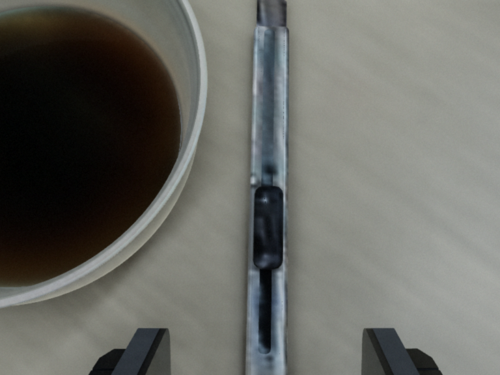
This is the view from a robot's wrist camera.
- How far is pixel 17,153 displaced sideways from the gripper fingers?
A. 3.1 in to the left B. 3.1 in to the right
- A
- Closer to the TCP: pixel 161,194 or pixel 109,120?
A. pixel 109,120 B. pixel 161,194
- B
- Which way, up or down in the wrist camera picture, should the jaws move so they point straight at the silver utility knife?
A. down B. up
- B
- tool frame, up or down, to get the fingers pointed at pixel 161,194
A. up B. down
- A
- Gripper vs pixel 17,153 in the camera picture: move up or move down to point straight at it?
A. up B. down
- A
